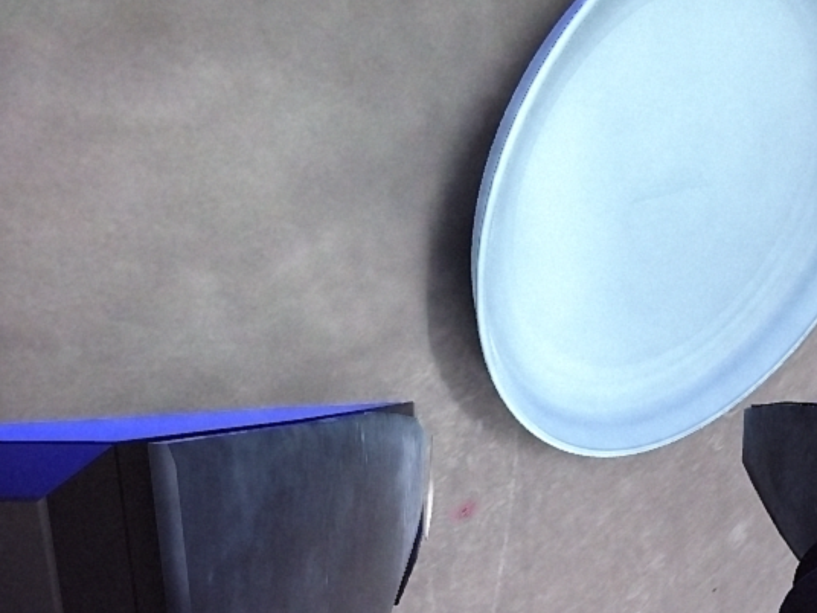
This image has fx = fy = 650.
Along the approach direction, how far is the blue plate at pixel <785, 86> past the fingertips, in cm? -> ~15.2 cm
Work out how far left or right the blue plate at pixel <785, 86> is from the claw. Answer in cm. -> right by 9.4 cm
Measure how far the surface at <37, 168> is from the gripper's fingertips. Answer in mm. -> ~125 mm
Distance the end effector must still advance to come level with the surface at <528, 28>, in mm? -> ~94 mm
